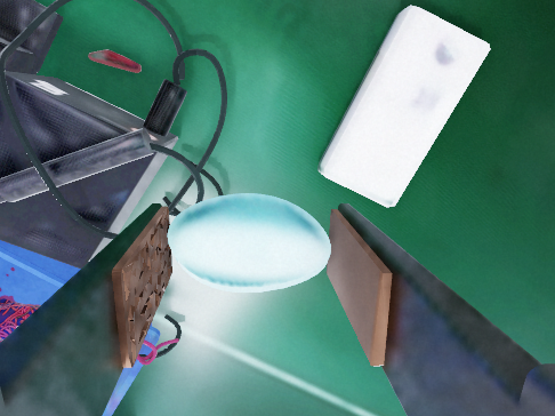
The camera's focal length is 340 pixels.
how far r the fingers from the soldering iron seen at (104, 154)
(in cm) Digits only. 14.5
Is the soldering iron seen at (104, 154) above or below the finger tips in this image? above
